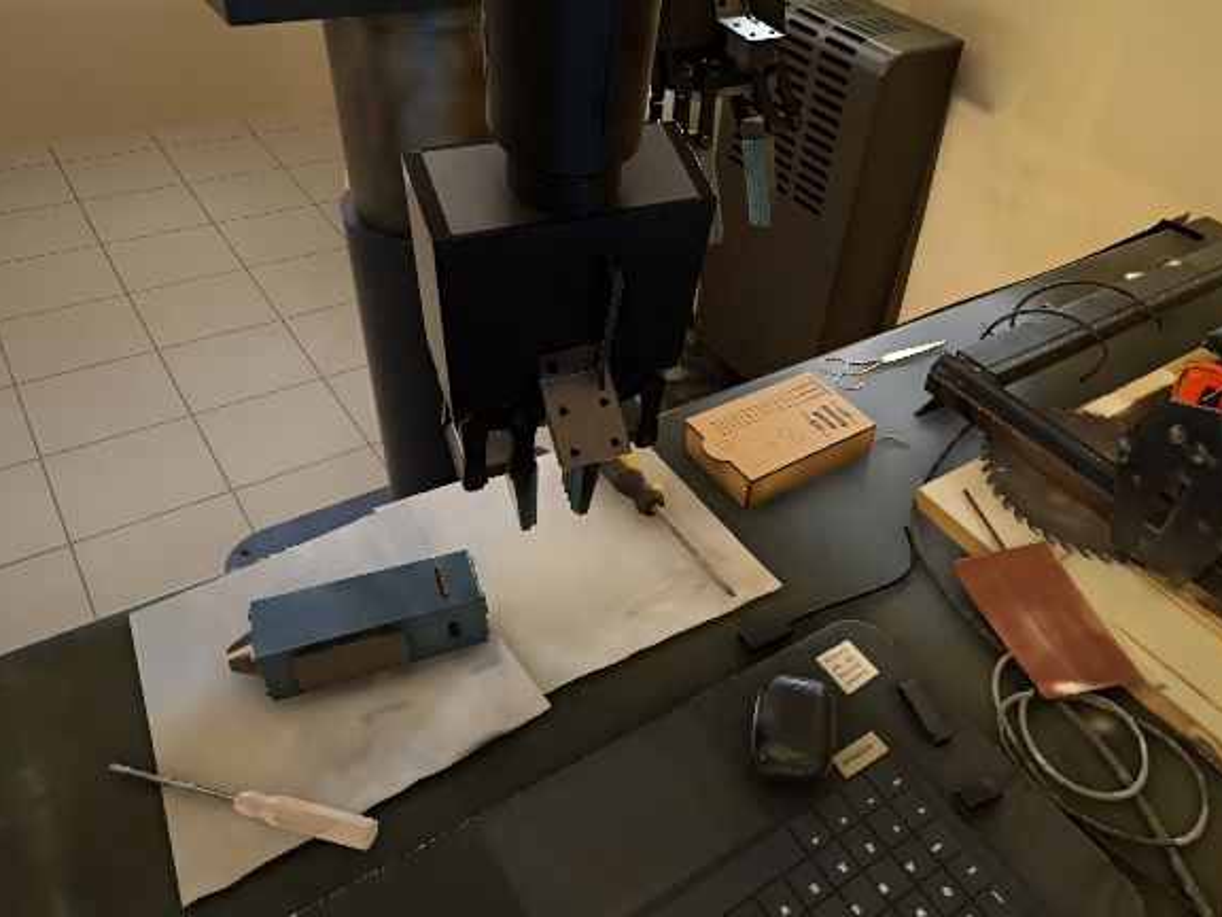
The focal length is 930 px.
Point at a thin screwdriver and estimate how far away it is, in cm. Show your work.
Position in the image: (359, 826)
Edges: (110, 766), (375, 836)
Size in the image = √((375 - 110)² + (836 - 766)²) = 274 px
Real size ≈ 14.8 cm
Distance = focal length × real size / size in the image = 930 × 14.8 / 274 = 50.2 cm
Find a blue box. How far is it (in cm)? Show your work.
Position in the image: (404, 623)
Edges: (344, 579), (368, 676)
Size in the image = √((368 - 344)² + (676 - 579)²) = 100 px
Real size ≈ 5.9 cm
Distance = focal length × real size / size in the image = 930 × 5.9 / 100 = 54.9 cm
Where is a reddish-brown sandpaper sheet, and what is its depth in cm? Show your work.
Position in the image: (1055, 665)
Edges: (996, 552), (1094, 689)
Size in the image = √((1094 - 996)² + (689 - 552)²) = 168 px
Real size ≈ 11.5 cm
Distance = focal length × real size / size in the image = 930 × 11.5 / 168 = 63.7 cm
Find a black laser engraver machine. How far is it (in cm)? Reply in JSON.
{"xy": [1165, 506], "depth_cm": 63.4}
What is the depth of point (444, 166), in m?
0.291
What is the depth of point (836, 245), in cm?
158.0
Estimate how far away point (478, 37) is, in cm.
69.9
